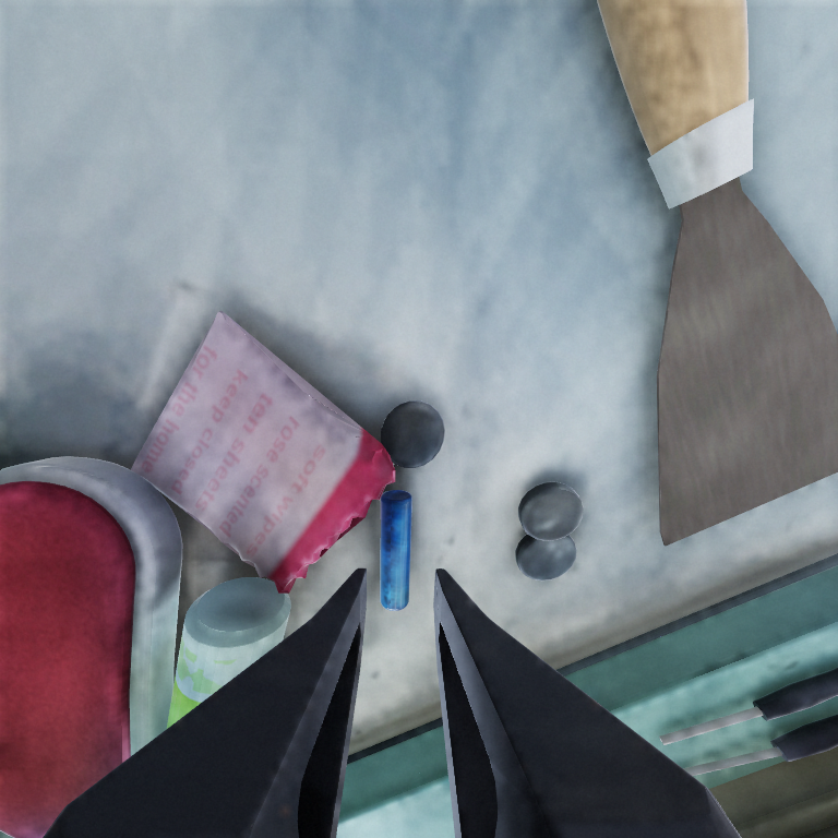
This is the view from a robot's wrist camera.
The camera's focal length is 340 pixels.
Determine the physical width of the pink sachet.
About 0.066 m
What's the grasp width for the black disc at (406, 428)?
About 0.020 m
What depth would a depth sensor at the camera report for the pink sachet?
About 0.100 m
